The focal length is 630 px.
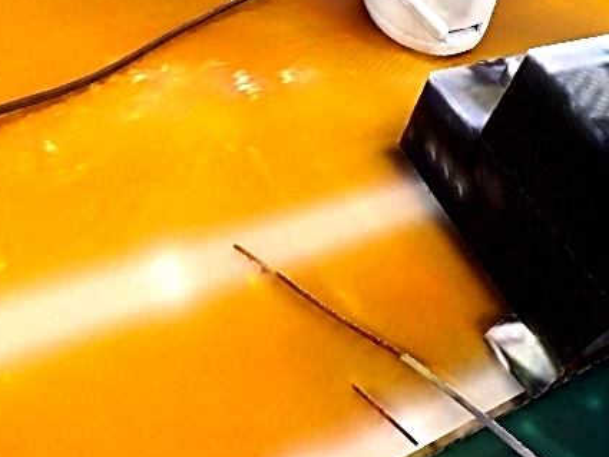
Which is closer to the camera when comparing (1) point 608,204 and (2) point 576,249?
(1) point 608,204

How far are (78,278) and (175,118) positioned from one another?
132 millimetres

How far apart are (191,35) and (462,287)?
273mm

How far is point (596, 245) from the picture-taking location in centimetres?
31.2

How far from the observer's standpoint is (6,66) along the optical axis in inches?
16.50

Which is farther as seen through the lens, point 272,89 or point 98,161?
point 272,89

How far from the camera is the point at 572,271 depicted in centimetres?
33.2

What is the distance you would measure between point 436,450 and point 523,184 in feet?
0.487

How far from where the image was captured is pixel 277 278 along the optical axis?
36.8cm

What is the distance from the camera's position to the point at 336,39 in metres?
0.505

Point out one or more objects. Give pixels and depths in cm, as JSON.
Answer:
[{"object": "small block", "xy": [536, 357], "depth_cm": 36.1}]

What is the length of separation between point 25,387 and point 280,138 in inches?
8.52

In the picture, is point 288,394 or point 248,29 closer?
point 288,394

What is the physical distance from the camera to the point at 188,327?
341mm

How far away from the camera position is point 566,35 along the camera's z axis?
0.577 metres

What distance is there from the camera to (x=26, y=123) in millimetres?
396

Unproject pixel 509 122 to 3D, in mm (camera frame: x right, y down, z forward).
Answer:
(113, -59, 341)

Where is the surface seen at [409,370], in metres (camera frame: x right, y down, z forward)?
(0.058, 0.077, 0.352)
